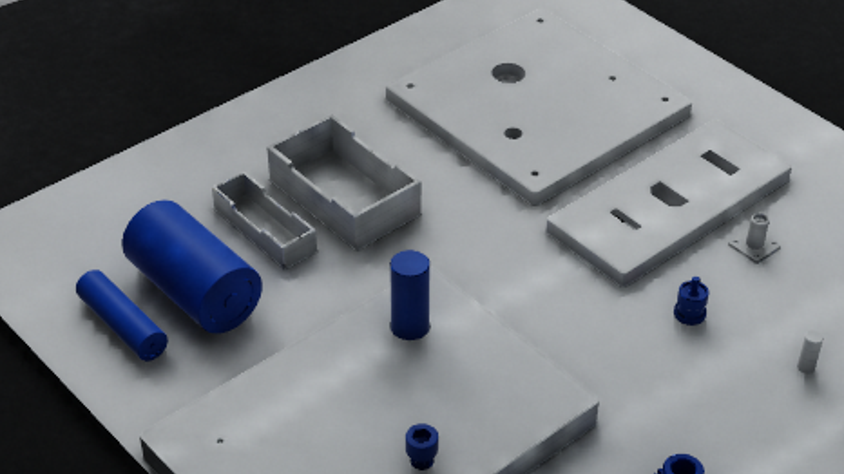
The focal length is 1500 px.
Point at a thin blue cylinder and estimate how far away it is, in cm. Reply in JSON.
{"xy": [131, 317], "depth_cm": 62.2}
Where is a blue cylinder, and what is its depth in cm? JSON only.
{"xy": [413, 275], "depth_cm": 59.3}
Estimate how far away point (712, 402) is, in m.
0.615
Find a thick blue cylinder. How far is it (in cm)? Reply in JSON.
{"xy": [209, 263], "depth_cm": 62.0}
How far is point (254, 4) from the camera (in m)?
0.826
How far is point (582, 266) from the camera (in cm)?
67.2
